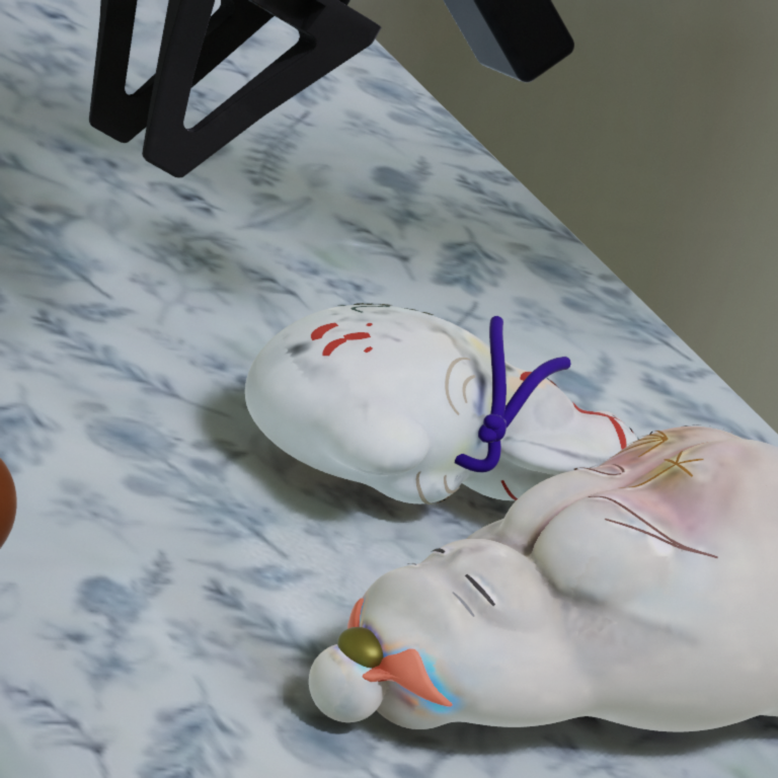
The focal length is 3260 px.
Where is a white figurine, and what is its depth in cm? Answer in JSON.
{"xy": [372, 371], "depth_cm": 106.6}
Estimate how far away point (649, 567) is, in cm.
96.8
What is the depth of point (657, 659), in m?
0.969
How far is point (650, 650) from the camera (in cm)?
96.8
